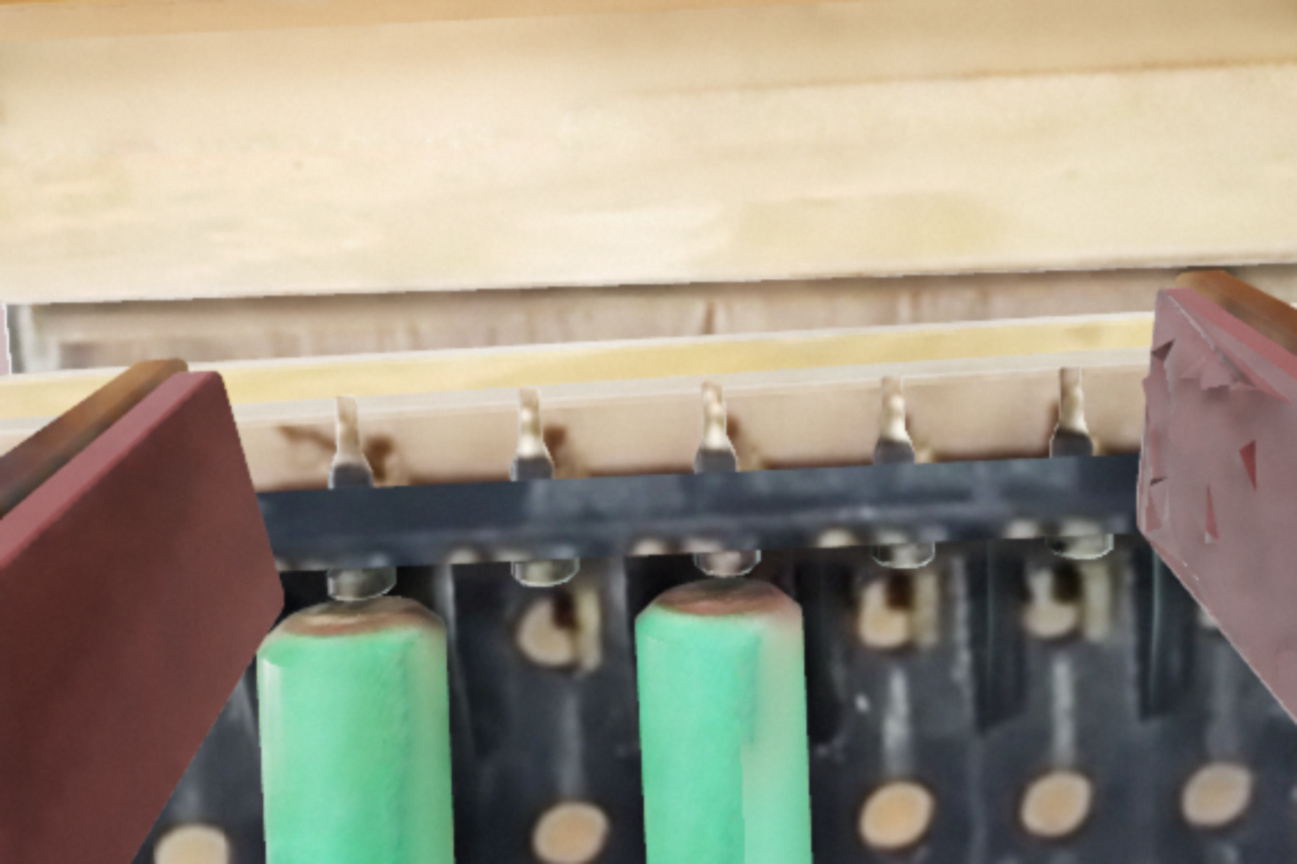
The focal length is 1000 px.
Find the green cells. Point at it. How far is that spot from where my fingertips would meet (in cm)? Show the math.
Where the fingertips would meet: at (699, 450), depth ≈ 8.0 cm
Green cells: at (695, 633), depth ≈ 10.7 cm
Ahead = object depth - fingertip depth = 10.7 - 8.0 = 2.7 cm
Right of the fingertips ≈ -0.1 cm
Down from the fingertips ≈ 2.2 cm
Distance = √(ahead² + right² + down²) = √(2.7² + (-0.1)² + 2.2²) = 3.5 cm
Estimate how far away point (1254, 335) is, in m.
0.066
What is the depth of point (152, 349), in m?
0.186
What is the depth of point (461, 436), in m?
0.122
